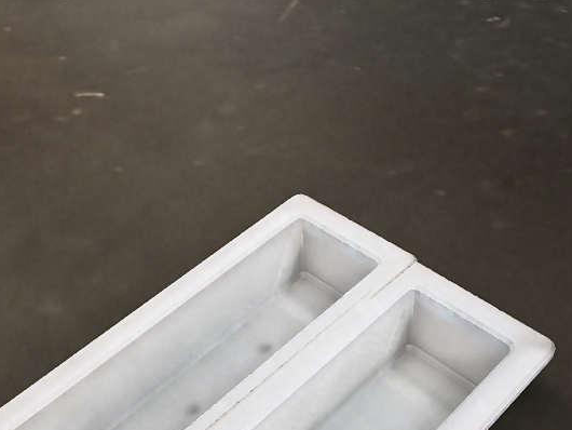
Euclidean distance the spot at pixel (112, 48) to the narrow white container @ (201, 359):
19.0 cm.
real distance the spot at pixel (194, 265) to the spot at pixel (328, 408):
8.2 cm.
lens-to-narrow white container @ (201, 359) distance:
16.9 cm.
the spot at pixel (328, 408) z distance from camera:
15.3 cm.
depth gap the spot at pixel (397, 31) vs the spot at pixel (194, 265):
9.3 cm.
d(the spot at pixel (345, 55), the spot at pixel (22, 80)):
12.4 cm.
